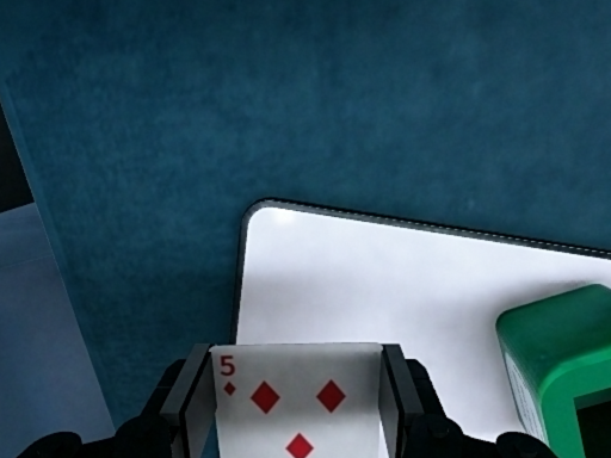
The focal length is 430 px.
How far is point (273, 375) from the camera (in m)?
0.141
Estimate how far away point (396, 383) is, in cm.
12.1
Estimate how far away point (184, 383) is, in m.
0.121
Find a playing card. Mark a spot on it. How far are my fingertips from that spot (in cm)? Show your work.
Where the fingertips would meet: at (297, 373), depth ≈ 14.5 cm
Playing card: at (279, 413), depth ≈ 14.7 cm
Ahead = object depth - fingertip depth = 14.7 - 14.5 = 0.2 cm
Right of the fingertips ≈ -0.6 cm
Down from the fingertips ≈ 1.4 cm
Total distance = √(ahead² + right² + down²) = √(0.2² + (-0.6)² + 1.4²) = 1.5 cm
